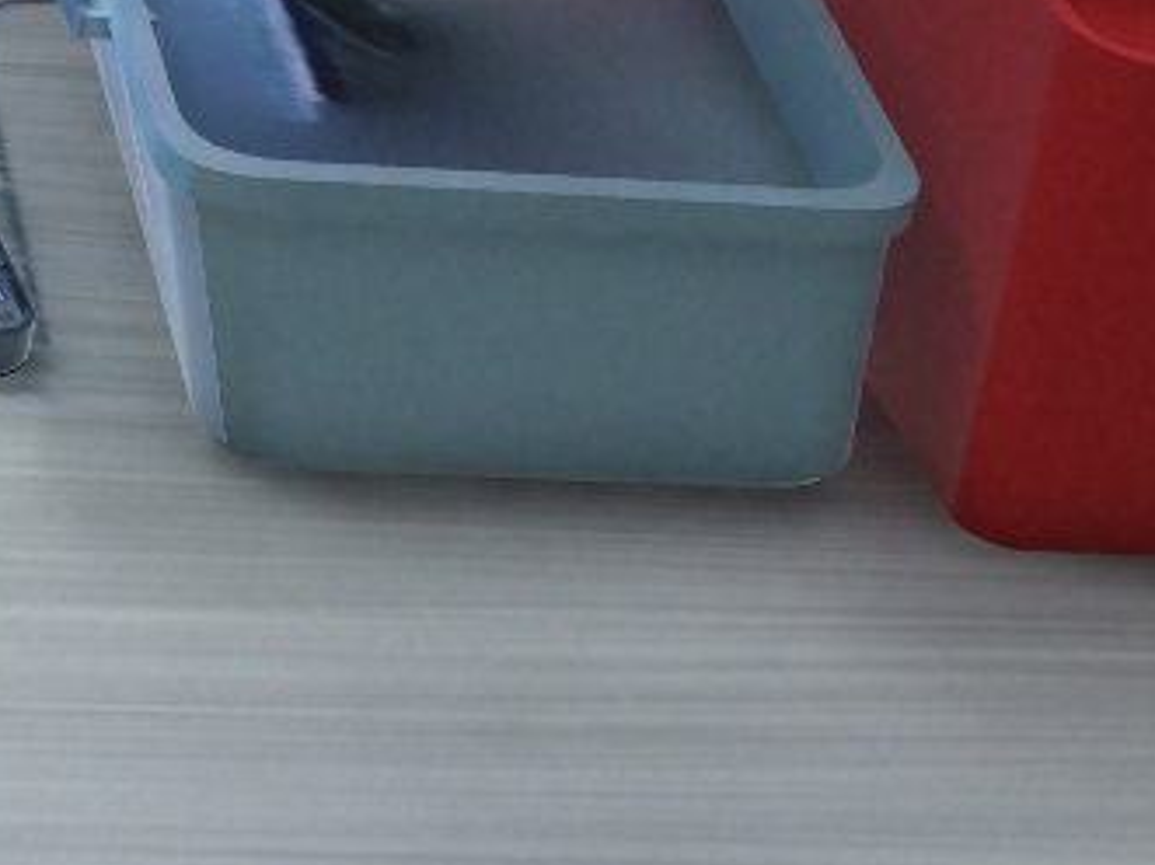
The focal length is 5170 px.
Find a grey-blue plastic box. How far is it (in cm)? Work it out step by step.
Pixel: (336, 197)
Opposite edges: (105, 90), (906, 152)
Apparent size = √((906 − 105)² + (152 − 90)²) = 803 px
Physical size ≈ 12.1 cm
Distance from the camera = focal length × physical size / apparent size = 5170 × 12.1 / 803 = 77.9 cm
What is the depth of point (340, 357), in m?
0.753
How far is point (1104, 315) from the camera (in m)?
0.754
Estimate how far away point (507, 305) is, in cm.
75.4
